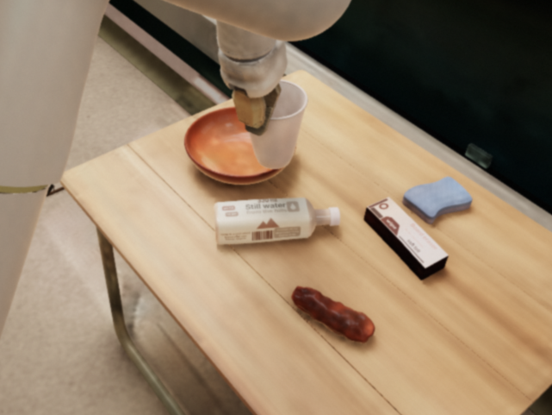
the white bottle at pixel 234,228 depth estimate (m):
0.996
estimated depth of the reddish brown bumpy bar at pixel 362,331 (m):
0.886
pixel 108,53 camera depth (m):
2.251
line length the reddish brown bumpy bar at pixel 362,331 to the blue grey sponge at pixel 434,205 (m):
0.307
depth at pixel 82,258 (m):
1.575
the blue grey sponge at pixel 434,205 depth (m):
1.082
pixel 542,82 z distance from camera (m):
1.118
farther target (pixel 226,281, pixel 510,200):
pixel 510,200
